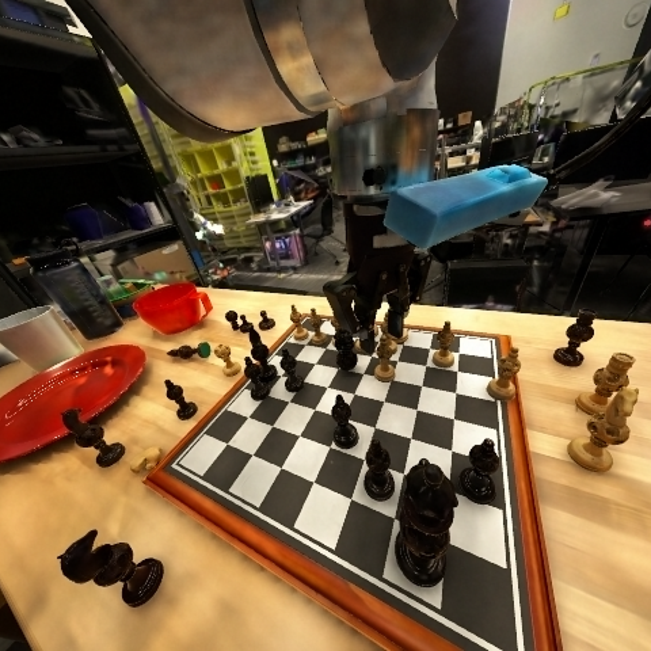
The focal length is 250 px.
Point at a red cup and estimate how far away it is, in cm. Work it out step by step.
Position in the image: (166, 313)
Edges: (145, 322), (204, 293)
Apparent span = sqrt((204 - 145)^2 + (322 - 293)^2) = 66 px
Actual span ≈ 14.3 cm
Depth = focal length * actual span / apparent span = 250 * 14.3 / 66 = 54.2 cm
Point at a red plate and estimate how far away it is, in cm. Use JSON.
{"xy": [40, 425], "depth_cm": 40.8}
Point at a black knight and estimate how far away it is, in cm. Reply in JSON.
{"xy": [111, 566], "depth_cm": 19.1}
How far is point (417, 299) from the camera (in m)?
0.309
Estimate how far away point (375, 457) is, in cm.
20.9
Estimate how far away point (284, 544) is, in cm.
21.5
